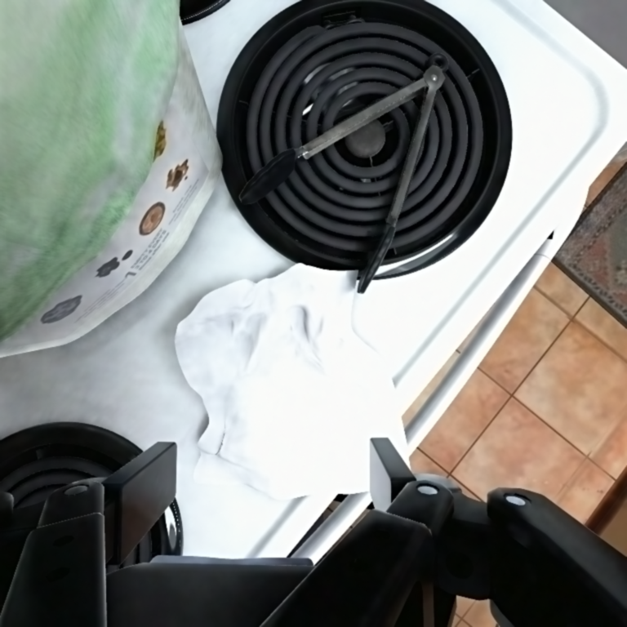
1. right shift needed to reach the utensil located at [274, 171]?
no
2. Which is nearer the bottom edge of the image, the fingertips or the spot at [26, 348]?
The fingertips are closer to the bottom edge than the spot at [26, 348].
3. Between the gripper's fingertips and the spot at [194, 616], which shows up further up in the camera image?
The gripper's fingertips are further up in the camera image.
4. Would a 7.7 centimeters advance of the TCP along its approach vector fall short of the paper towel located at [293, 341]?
yes
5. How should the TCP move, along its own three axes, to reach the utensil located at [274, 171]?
In the tool frame, the offset from the fingertips to the utensil located at [274, 171] is 1.3 centimeters left, 16.8 centimeters up and 9.8 centimeters forward.
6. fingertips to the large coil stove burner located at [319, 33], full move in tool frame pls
Using the gripper's own axes, the move from the fingertips to the large coil stove burner located at [319, 33] is 2.0 centimeters right, 29.6 centimeters up and 12.3 centimeters forward.
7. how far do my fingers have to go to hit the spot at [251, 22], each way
To get to the spot at [251, 22]: 3.7 centimeters left, 31.2 centimeters up and 13.0 centimeters forward.
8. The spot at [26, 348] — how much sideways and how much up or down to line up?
Approximately 15.8 centimeters left and 4.2 centimeters up.
